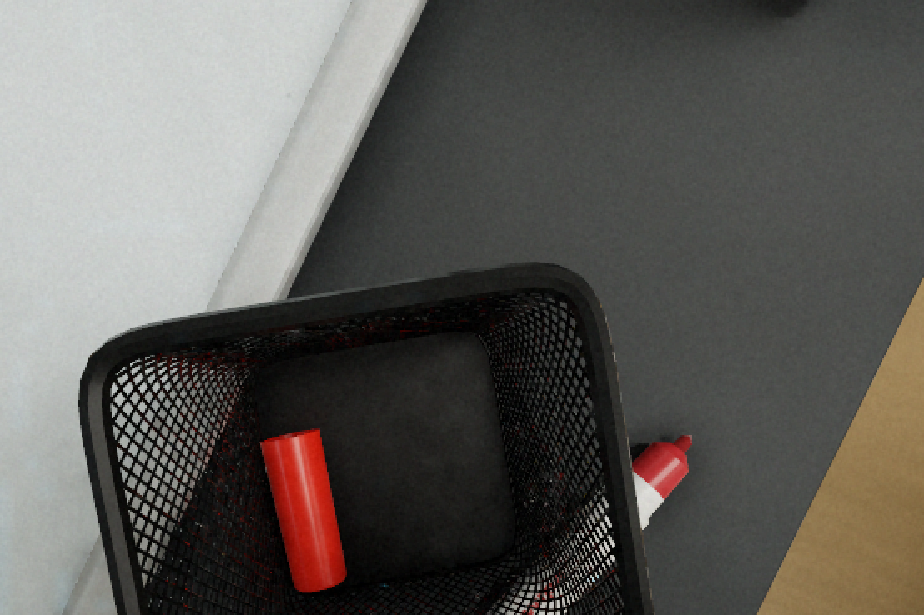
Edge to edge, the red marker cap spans 0.016 meters.
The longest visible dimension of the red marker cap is 0.046 meters.
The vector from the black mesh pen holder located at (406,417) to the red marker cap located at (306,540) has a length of 0.046 meters.
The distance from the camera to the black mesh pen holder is 0.216 meters.
